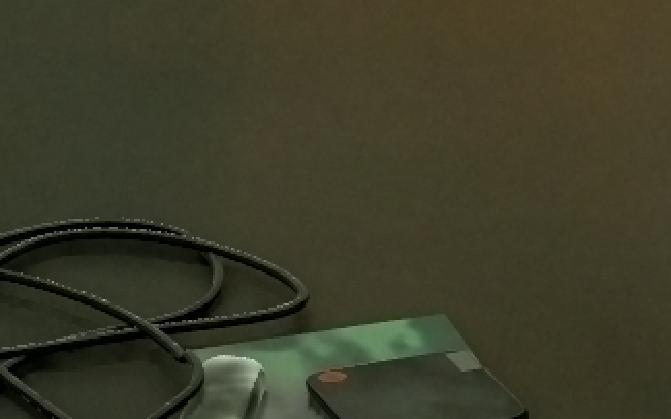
Work out how far the elongated rounded box at (234, 397) is from the camera's viewpoint. Give it in metres.
1.51 metres.
Compute the depth of the spot at pixel (657, 261) in camera coordinates. Give it in metres.
1.69 metres.
At what distance from the camera does the spot at pixel (465, 201) appear? Give it in metres.
1.76 metres.
Could you estimate how far the spot at pixel (500, 269) is from the camera? Give it in metres.
1.68 metres.
